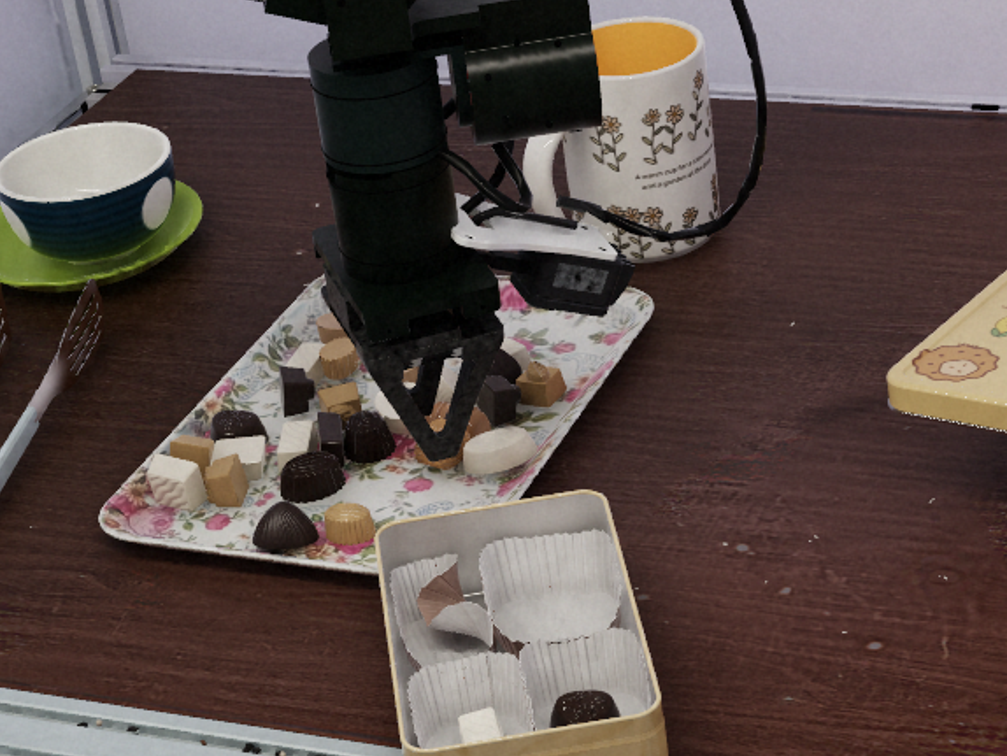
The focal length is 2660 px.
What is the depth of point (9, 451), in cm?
145.7
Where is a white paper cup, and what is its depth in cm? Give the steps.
Location: (560, 593)
Endpoints: (486, 605), (618, 574)
Size in the image = √((618 − 486)² + (605 − 574)²) = 136 px
Physical size ≈ 6.7 cm
Distance from the camera = focal length × physical size / size in the image = 2660 × 6.7 / 136 = 131.0 cm
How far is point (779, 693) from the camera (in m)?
1.226
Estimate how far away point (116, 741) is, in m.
1.255
